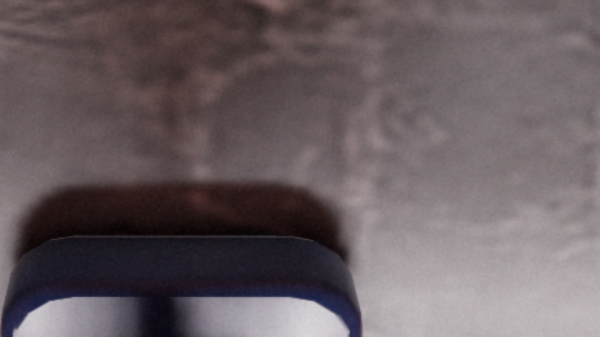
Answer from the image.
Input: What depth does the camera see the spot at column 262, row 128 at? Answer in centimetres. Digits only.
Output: 10.6
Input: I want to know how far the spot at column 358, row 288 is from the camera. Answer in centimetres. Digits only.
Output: 11.7
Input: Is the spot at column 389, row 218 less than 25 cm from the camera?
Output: yes
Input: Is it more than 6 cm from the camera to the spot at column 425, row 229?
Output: yes
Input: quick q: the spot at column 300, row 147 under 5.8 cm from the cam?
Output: no
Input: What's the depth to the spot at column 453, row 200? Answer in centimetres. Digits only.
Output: 11.2
